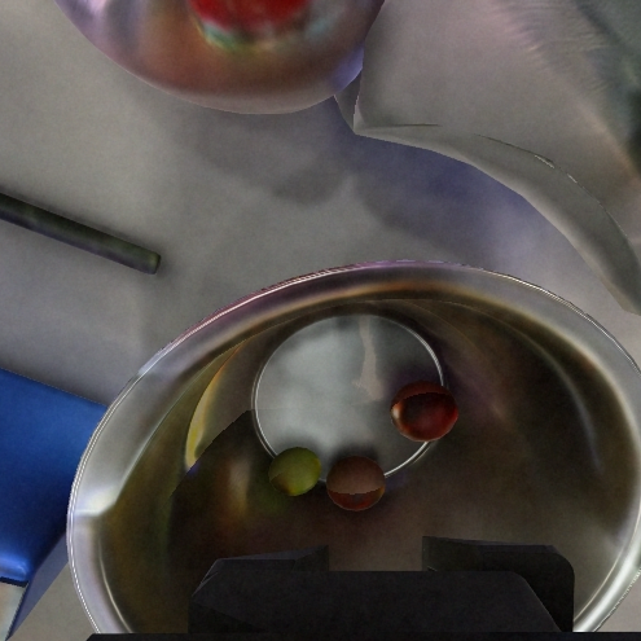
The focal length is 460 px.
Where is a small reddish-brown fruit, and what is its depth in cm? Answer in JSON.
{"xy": [343, 487], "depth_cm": 22.5}
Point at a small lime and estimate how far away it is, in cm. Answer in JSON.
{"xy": [304, 469], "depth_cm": 22.2}
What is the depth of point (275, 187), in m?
0.193
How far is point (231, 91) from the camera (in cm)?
11.4
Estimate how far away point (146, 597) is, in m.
0.149
